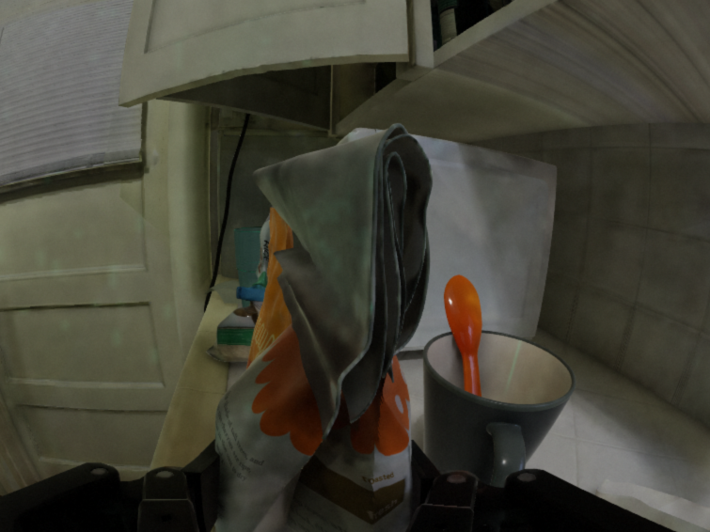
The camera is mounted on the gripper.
- camera range to the orange spoon at [457, 287]: 0.239m
- the food bag at [303, 421] → the orange spoon at [457, 287] length: 0.185m
- the surface at [363, 435] z distance from camera: 0.071m
- less depth (the surface at [174, 199] vs the food bag at [303, 421]): the food bag at [303, 421]
- the surface at [174, 360] → the surface at [174, 199] length: 0.491m
- nearer of the surface at [174, 360] and the surface at [678, 199]: the surface at [678, 199]
- depth at the surface at [15, 300]: 0.680m
